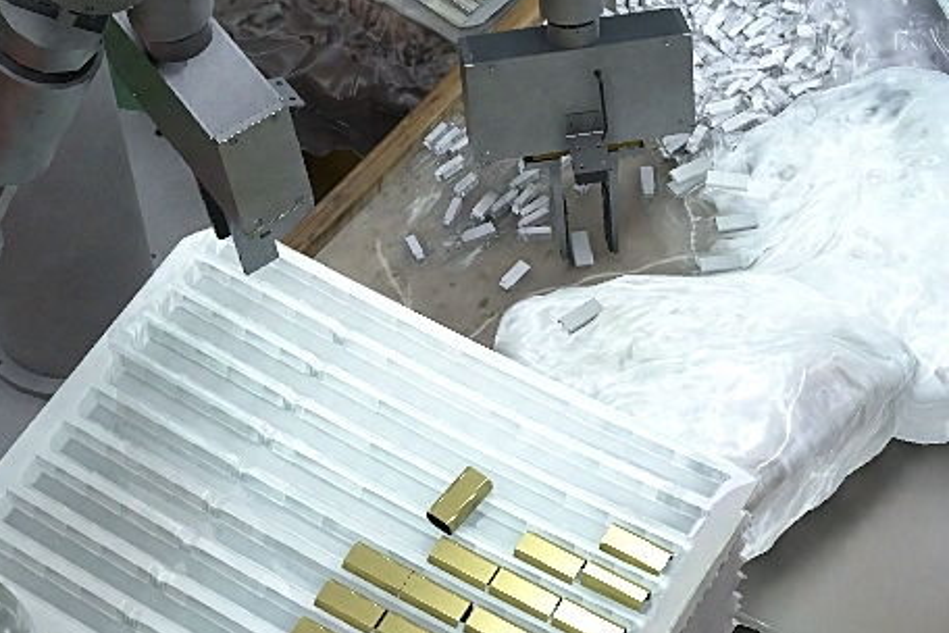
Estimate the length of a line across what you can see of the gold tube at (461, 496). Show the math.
Real span ≈ 4.1 cm
Opposite edges: (436, 526), (482, 474)
Apparent span = √((482 − 436)² + (526 − 474)²) = 69 px
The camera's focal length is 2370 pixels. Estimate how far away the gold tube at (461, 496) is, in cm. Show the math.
Depth = focal length × real span / apparent span = 2370 × 4.1 / 69 = 140.8 cm
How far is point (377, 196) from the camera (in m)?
1.86
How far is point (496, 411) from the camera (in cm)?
145.3
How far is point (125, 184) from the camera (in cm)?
206.2
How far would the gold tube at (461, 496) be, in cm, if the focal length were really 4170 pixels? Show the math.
Depth = focal length × real span / apparent span = 4170 × 4.1 / 69 = 247.8 cm
